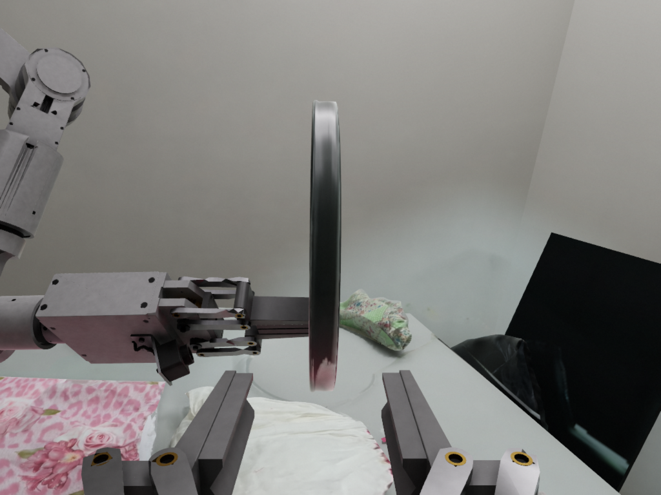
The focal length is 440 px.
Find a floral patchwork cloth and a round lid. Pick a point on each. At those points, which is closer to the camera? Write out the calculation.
Floral patchwork cloth: at (374, 323), depth ≈ 82.4 cm
Round lid: at (321, 211), depth ≈ 20.9 cm
Depths: 20.9 < 82.4
Closer to the camera: round lid
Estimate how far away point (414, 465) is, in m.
0.14
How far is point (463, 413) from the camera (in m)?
0.65
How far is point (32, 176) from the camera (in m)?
0.45
